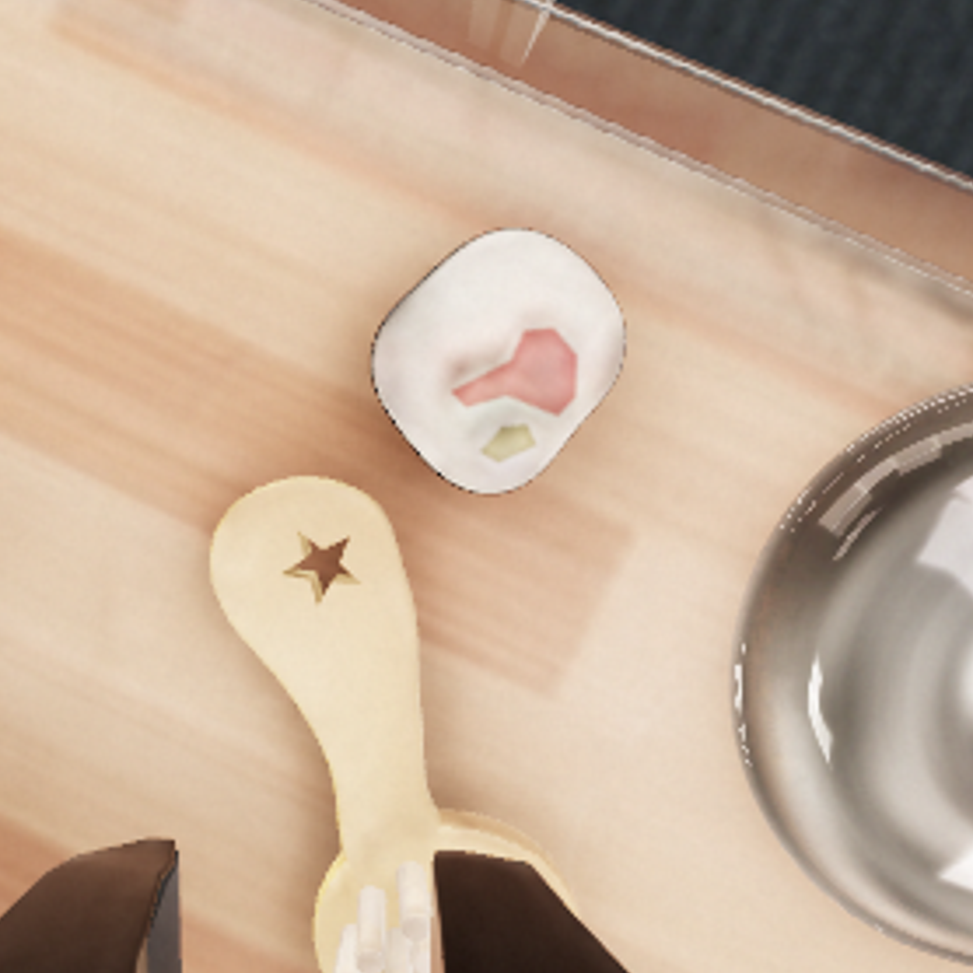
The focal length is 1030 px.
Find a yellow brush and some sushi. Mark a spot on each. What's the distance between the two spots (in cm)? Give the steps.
Yellow brush: at (365, 673), depth ~ 15.3 cm
Sushi: at (537, 348), depth ~ 13.4 cm
Difference in the image plane ~ 5.0 cm
Depth difference = 15.3 - 13.4 = 1.9 cm
Total distance = sqrt(difference in the image plane**2 + depth difference**2) = sqrt(5.0**2 + 1.9**2) = 5.3 cm
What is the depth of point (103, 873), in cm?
10.1
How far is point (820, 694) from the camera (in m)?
0.148
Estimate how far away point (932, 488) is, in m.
0.144
